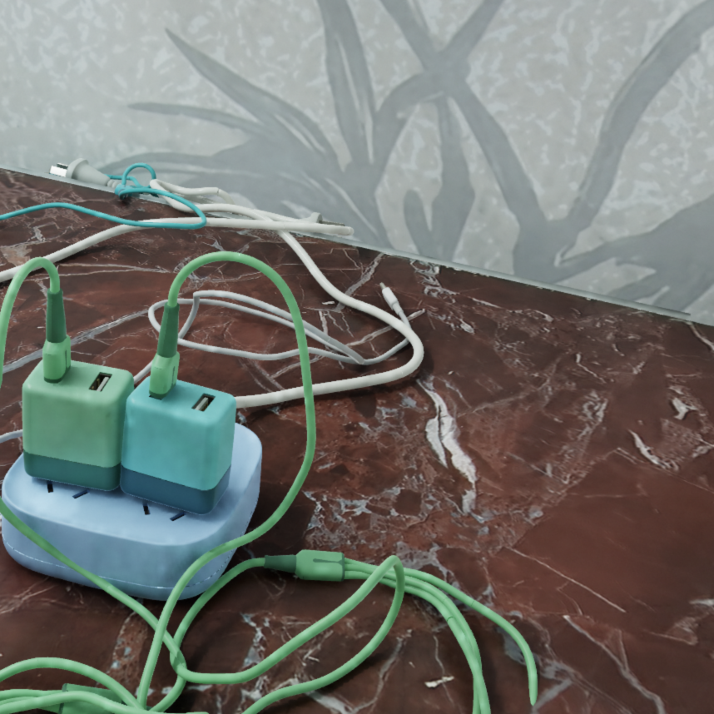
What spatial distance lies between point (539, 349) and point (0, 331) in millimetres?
385

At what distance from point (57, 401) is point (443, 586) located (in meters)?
0.177

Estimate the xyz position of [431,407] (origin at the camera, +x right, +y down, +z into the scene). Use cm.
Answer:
(4.1, 2.8, 60.7)

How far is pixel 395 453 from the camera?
563 millimetres

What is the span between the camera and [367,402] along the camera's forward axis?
604mm

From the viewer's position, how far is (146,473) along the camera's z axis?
0.443 metres

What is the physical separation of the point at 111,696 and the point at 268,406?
0.711 ft

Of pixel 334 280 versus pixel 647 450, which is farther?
pixel 334 280

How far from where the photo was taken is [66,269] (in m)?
0.702

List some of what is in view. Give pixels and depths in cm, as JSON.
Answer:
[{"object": "green plug", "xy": [70, 441], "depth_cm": 44.1}, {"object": "teal cable", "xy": [122, 190], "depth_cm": 81.5}, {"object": "white usb cable", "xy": [235, 352], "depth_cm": 58.7}]

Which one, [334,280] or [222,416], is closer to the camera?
[222,416]

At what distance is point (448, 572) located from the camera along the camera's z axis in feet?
1.594

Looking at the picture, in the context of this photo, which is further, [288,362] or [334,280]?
[334,280]

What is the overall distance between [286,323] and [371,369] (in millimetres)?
64

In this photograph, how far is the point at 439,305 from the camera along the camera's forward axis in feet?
2.368

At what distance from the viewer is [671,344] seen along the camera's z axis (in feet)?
2.341

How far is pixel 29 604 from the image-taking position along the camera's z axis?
1.439 feet

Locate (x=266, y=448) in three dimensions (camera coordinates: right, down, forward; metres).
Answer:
(-0.046, 0.046, 0.553)
